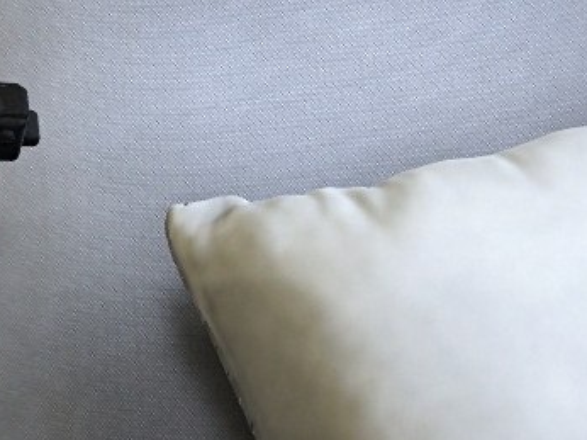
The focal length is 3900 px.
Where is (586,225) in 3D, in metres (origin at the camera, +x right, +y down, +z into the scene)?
(0.121, 0.002, 1.613)

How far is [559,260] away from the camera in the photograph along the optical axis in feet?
5.255

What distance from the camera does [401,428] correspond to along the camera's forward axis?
5.121 ft

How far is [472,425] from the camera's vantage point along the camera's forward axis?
1559mm

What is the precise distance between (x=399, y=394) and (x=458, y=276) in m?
0.058

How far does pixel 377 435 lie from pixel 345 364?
0.033 metres

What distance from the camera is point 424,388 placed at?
1566mm

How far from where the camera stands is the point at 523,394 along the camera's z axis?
5.142 feet

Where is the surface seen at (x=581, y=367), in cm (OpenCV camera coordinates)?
(11.7, 6.0, 158.0)

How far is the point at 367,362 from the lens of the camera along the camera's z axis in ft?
5.156

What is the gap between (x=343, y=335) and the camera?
1.577m

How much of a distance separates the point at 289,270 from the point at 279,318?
0.065 ft

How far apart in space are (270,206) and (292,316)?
0.056m

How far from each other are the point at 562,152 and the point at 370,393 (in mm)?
148

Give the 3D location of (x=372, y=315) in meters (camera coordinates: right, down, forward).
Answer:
(0.032, 0.038, 1.577)

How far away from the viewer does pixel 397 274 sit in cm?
158.5

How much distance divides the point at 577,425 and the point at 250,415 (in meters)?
0.140

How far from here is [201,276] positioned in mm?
1617
